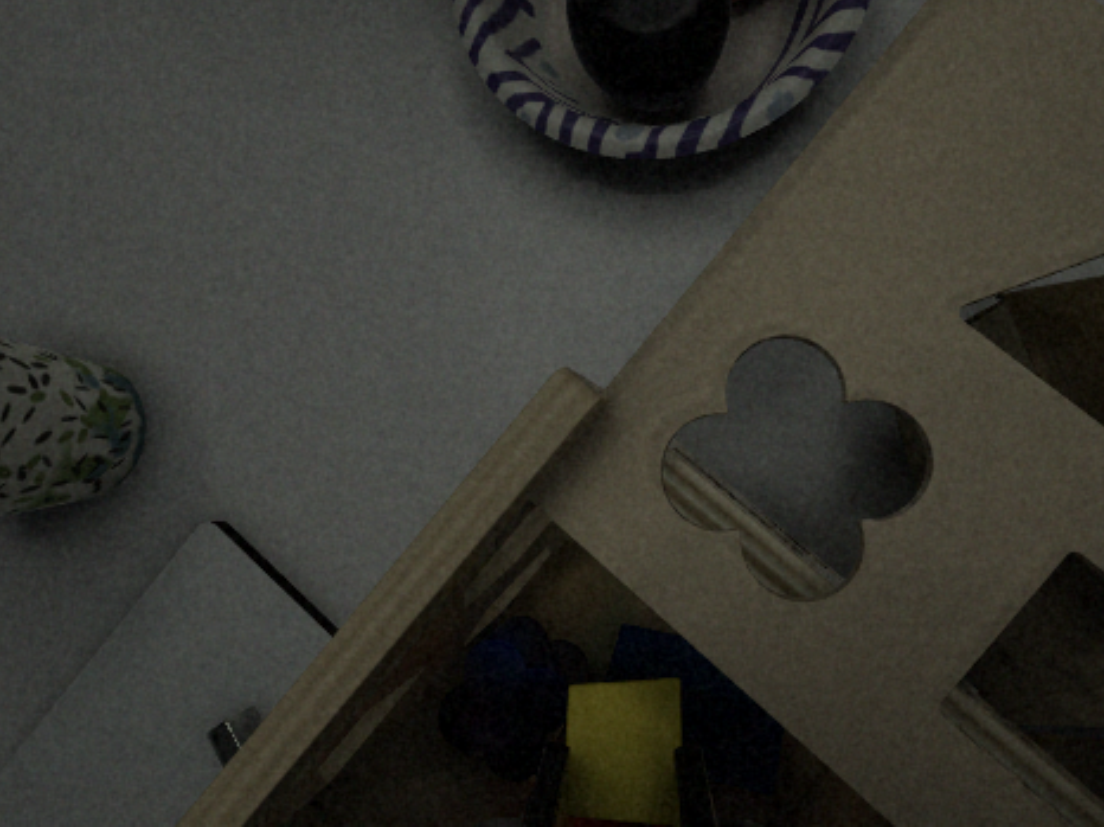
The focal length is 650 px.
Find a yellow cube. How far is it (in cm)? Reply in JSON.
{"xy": [638, 768], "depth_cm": 15.2}
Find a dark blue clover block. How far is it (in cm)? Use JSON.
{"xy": [510, 719], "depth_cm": 21.0}
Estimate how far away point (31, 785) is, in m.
0.264
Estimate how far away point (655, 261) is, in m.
0.256
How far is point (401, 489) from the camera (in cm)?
26.1
